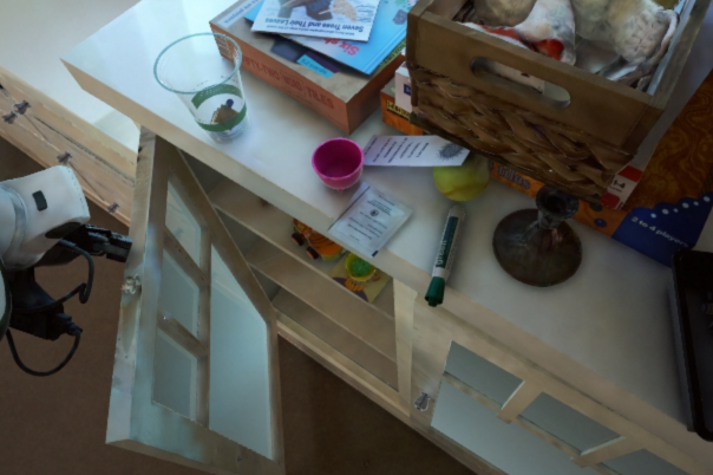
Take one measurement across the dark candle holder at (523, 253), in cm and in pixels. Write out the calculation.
Real size ≈ 9.1 cm
Edge pixels: (493, 236), (578, 236)
Size in pixels = 578 - 493 = 85 px
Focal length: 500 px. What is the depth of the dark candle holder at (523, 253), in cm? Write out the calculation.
Depth = focal length * real size / size in pixels = 500 * 9.1 / 85 = 53.5 cm
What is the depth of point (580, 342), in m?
0.491
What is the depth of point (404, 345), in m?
0.901
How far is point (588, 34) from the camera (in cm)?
41.9
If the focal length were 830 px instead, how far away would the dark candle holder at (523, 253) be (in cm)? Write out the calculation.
Depth = focal length * real size / size in pixels = 830 * 9.1 / 85 = 88.9 cm
